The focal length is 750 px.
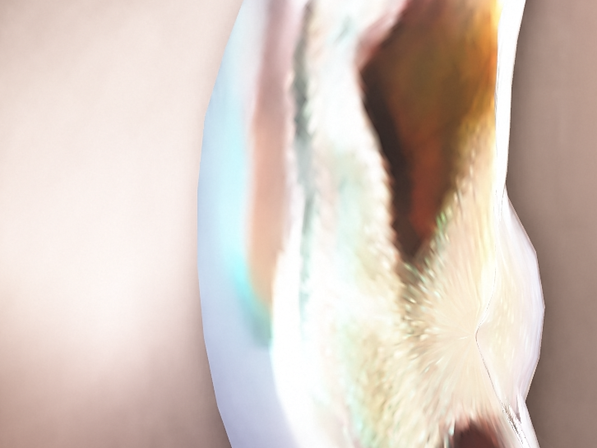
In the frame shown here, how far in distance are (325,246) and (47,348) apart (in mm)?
57

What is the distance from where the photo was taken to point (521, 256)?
93mm

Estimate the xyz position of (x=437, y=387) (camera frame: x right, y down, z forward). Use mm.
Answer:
(18, 22, 99)

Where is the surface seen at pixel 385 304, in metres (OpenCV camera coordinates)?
(0.012, 0.011, 0.100)

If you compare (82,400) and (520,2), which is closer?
(520,2)

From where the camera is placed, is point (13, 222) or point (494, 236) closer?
point (494, 236)

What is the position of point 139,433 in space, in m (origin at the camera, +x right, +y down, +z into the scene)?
(-0.028, 0.037, 0.131)

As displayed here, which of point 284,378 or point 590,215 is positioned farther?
point 590,215

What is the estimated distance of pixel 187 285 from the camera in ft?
0.424

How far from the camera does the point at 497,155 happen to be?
0.319 feet

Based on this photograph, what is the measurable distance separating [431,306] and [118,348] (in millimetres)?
59

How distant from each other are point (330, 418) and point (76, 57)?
7.3cm

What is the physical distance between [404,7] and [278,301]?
0.045 m

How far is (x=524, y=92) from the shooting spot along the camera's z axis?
0.127 m

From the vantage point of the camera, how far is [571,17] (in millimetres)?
126

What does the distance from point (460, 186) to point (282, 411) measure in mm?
41

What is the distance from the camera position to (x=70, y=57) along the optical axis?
0.127 metres

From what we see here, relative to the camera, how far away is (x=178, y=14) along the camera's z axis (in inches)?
4.97

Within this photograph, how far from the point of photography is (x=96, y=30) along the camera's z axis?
127mm

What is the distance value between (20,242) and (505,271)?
82mm

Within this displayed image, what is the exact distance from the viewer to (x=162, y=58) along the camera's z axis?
127mm
